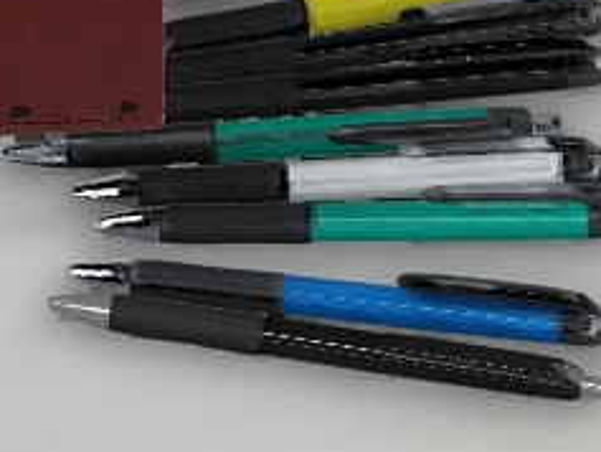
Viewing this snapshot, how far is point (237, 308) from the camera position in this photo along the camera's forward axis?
1.50 meters

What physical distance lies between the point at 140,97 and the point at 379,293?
0.469 feet

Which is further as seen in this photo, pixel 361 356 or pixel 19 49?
pixel 361 356

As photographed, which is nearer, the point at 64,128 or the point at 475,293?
the point at 64,128

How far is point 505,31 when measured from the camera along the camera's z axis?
154.3cm

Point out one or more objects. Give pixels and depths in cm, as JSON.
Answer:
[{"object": "blue click pen", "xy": [549, 305], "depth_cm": 149.1}, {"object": "black click pen", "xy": [500, 372], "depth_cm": 147.8}, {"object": "green click pen", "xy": [135, 143], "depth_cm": 152.1}]

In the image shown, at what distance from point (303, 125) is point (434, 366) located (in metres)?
0.08

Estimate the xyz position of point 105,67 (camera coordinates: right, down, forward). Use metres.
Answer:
(-0.045, -0.036, 1.359)

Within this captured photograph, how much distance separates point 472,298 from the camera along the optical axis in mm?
1494

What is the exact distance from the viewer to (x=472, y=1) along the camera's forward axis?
1543mm

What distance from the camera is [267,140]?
4.995 feet

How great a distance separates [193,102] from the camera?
1.53 meters

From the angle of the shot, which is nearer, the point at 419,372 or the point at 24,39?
the point at 24,39

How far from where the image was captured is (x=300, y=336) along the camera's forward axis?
148.6 cm

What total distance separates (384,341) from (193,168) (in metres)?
0.07

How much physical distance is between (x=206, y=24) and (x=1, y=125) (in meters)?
0.17

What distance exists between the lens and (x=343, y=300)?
149.3cm

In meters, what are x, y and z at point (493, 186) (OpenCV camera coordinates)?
(0.049, -0.010, 1.509)
